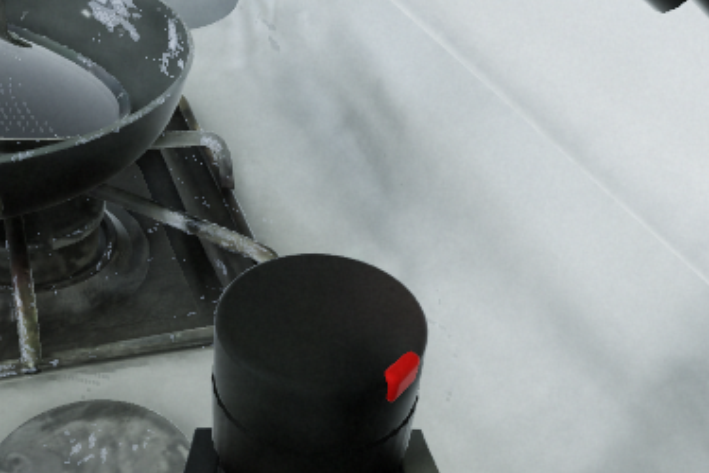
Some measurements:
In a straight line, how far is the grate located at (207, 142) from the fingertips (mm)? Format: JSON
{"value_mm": 235}
